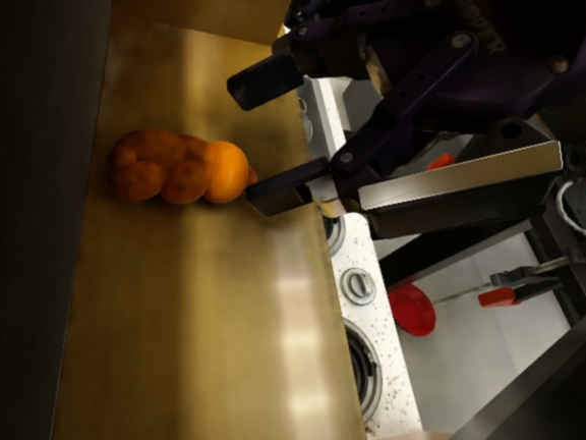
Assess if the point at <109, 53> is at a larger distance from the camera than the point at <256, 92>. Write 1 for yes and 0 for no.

1

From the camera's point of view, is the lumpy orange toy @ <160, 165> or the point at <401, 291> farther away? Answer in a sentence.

Checking the point at <401, 291> against the lumpy orange toy @ <160, 165>, the farther from the camera turns out to be the point at <401, 291>.

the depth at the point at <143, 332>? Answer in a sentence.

In camera coordinates, the point at <143, 332> has a depth of 15.0 cm.

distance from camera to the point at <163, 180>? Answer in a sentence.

Relative to the camera, the point at <163, 180> sits at a depth of 16.8 cm.

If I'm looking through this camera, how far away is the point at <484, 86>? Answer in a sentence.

The distance from the camera to the point at <484, 86> comes out to 12.9 cm.

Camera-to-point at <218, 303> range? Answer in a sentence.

By my estimate, the point at <218, 303> is 16.8 cm from the camera.

